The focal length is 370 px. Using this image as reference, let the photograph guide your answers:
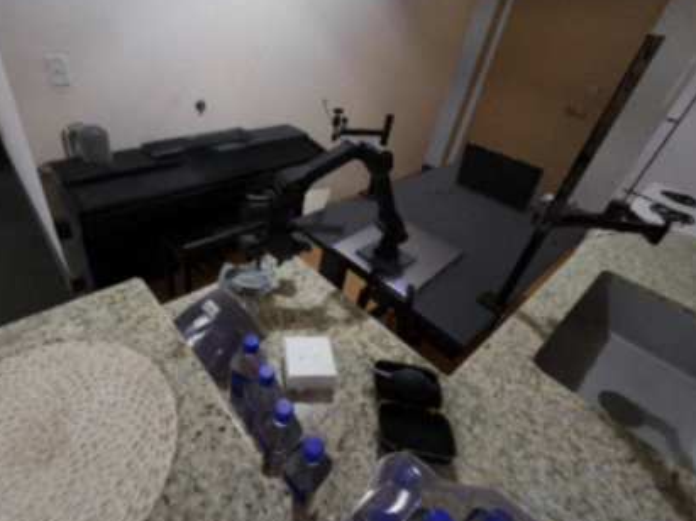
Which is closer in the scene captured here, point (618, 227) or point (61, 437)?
point (61, 437)

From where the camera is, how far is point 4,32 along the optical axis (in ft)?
3.576

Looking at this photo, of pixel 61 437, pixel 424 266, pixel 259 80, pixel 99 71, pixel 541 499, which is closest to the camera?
pixel 61 437

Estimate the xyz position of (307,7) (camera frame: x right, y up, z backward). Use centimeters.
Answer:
(-24.6, 145.5, -199.8)

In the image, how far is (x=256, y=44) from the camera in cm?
188.0

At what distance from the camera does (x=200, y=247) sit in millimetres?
1639

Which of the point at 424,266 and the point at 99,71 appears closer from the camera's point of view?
the point at 424,266

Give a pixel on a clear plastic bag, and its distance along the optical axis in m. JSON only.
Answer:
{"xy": [237, 283], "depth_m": 0.942}

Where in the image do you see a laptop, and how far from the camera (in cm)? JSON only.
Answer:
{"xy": [503, 175], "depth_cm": 170.6}

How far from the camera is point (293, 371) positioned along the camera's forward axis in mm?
756

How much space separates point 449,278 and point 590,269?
509mm

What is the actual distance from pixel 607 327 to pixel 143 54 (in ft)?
7.110

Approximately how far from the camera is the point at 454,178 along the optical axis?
1.952 metres

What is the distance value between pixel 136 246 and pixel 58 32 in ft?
3.529

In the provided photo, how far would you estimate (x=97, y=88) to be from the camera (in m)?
1.409

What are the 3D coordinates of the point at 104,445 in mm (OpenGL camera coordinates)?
(-353, -266, -494)

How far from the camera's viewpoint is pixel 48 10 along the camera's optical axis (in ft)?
3.780

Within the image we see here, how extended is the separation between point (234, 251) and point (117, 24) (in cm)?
144.0

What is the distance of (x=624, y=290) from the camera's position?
1.429 meters
